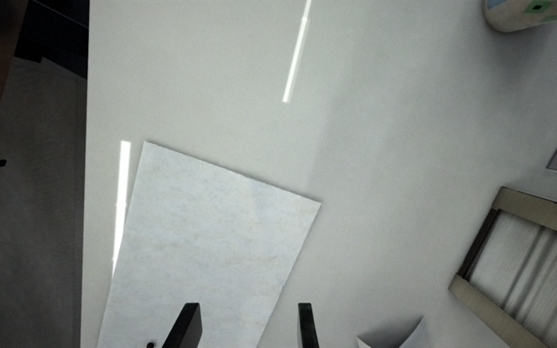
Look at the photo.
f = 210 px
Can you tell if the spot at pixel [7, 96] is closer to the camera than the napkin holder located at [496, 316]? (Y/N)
N.

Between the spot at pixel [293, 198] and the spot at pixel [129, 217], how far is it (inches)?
They're about 6.6in apart.

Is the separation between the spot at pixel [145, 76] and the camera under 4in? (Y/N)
N.

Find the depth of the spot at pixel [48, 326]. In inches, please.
Maybe 49.5in.

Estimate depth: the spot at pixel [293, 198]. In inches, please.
8.5in or so.

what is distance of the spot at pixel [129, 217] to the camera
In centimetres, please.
21.2cm or so.

